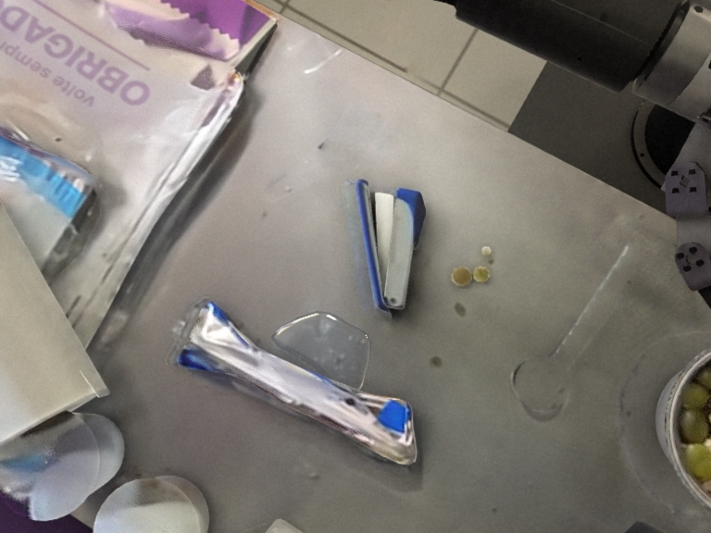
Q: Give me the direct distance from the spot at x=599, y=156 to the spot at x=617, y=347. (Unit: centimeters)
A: 54.9
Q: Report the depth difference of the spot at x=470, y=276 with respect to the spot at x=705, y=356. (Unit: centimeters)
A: 7.8
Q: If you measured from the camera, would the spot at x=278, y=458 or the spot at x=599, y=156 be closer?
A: spot at x=278, y=458
